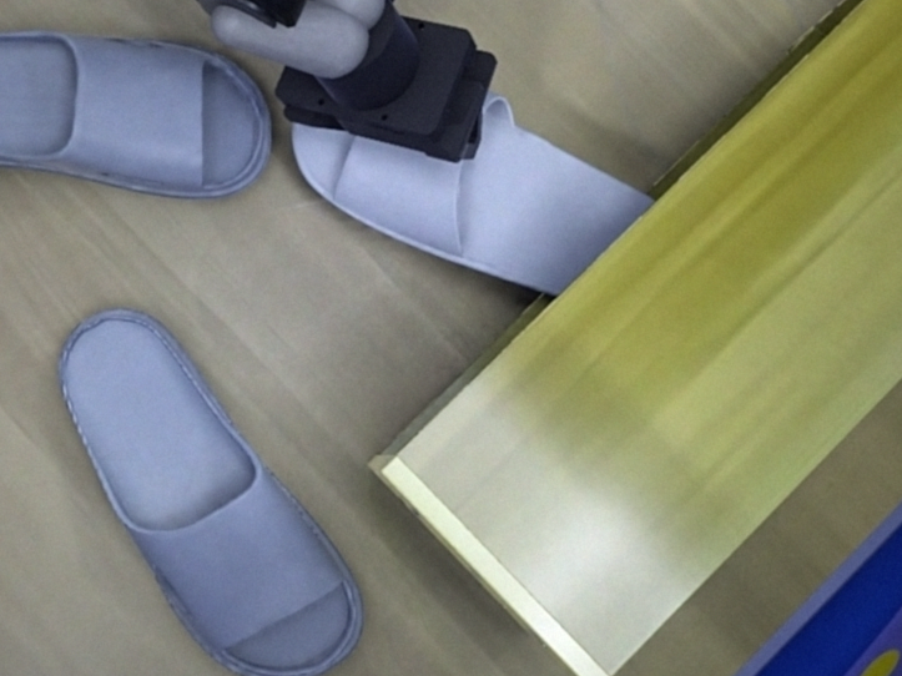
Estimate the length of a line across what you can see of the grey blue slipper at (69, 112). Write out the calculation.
Actual span ≈ 9.7 cm
Endpoints: (61, 174), (81, 33)
Span in pixels = sqrt((81 - 61)^2 + (174 - 33)^2) = 142 px
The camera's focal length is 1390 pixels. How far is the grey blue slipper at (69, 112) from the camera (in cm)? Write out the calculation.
Depth = focal length * actual span / span in pixels = 1390 * 9.7 / 142 = 95.0 cm
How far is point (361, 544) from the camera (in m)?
0.92
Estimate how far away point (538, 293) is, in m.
0.95
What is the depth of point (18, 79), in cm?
95.2
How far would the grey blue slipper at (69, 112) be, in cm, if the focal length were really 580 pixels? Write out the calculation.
Depth = focal length * actual span / span in pixels = 580 * 9.7 / 142 = 39.6 cm
